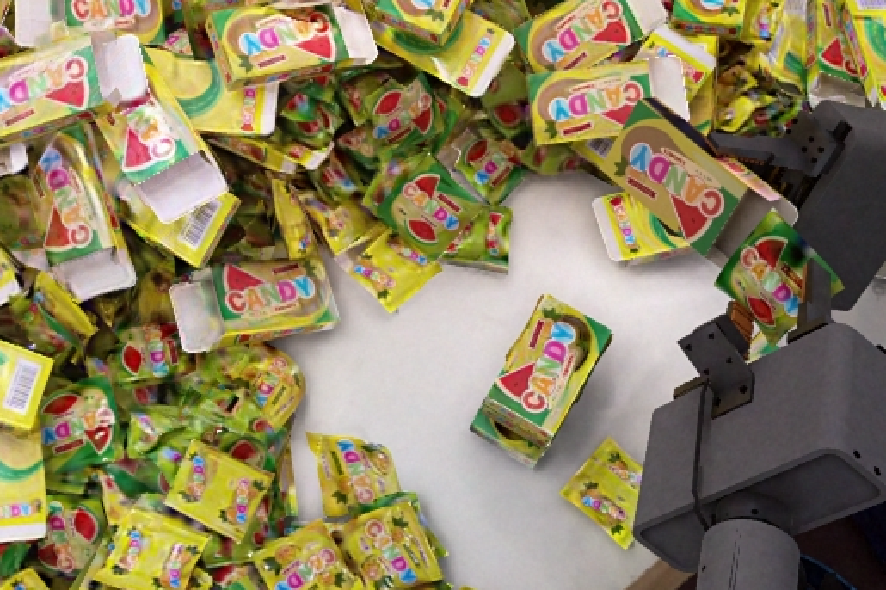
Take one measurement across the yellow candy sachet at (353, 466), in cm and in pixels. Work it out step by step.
Physical size ≈ 5.6 cm
Edge pixels: (318, 475), (392, 458)
Size in pixels = sqrt((392 - 318)^2 + (475 - 458)^2) = 76 px
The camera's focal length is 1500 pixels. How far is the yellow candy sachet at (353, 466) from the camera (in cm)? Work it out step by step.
Depth = focal length * physical size / size in pixels = 1500 * 5.6 / 76 = 110.5 cm
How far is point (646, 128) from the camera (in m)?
0.944
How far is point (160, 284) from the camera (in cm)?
112.2
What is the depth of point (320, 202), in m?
1.164
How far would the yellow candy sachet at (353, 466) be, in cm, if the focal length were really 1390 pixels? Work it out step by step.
Depth = focal length * physical size / size in pixels = 1390 * 5.6 / 76 = 102.4 cm
